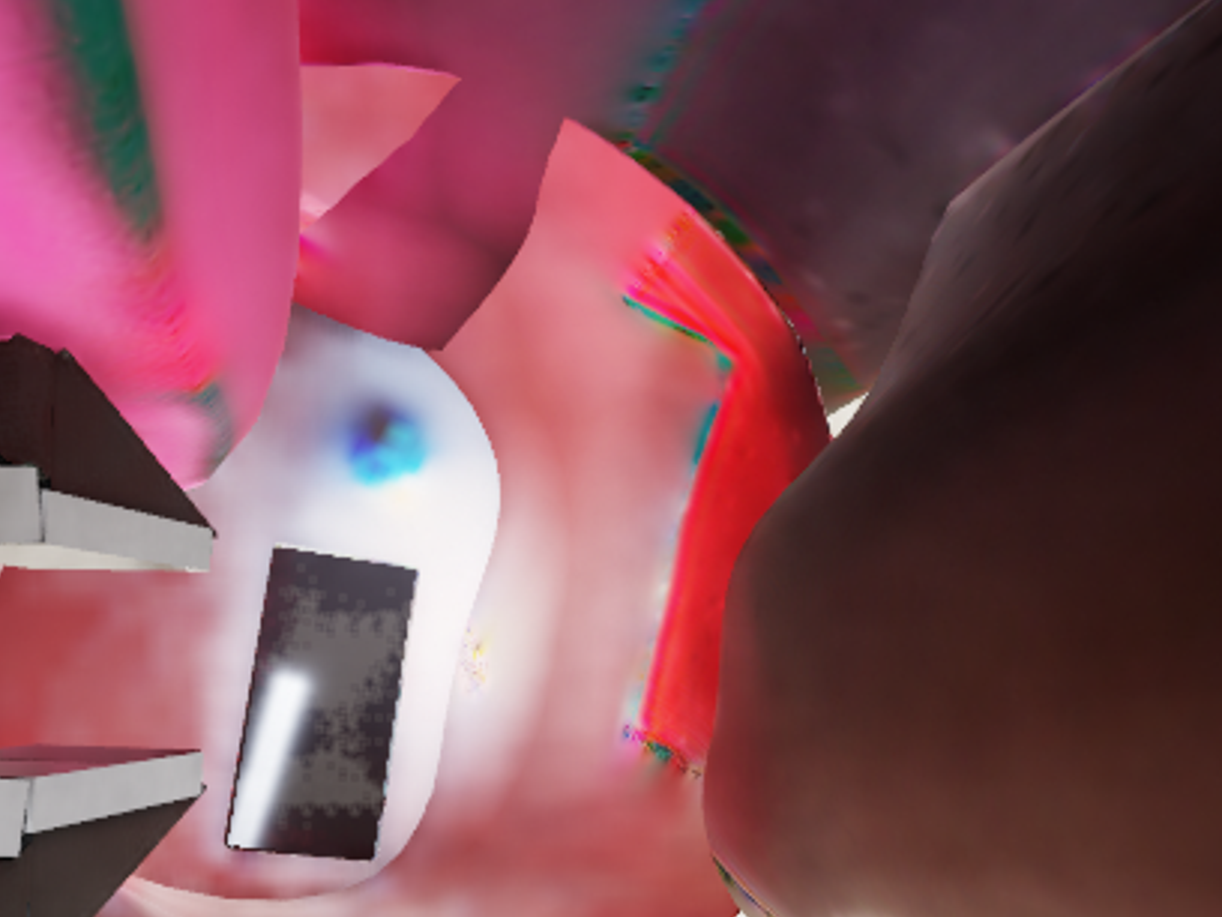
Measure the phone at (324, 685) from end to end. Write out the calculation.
Physical size ≈ 13.7 cm
Opposite edges: (299, 856), (344, 555)
Size in the image = √((344 - 299)² + (856 - 555)²) = 304 px
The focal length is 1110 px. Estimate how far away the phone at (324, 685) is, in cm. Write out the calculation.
Distance = focal length · physical size / size in the image = 1110 · 13.7 / 304 = 50.0 cm
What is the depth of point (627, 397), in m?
0.446
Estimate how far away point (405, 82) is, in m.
0.308
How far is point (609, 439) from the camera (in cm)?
46.2
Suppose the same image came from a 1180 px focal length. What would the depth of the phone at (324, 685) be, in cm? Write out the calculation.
Distance = focal length · physical size / size in the image = 1180 · 13.7 / 304 = 53.2 cm
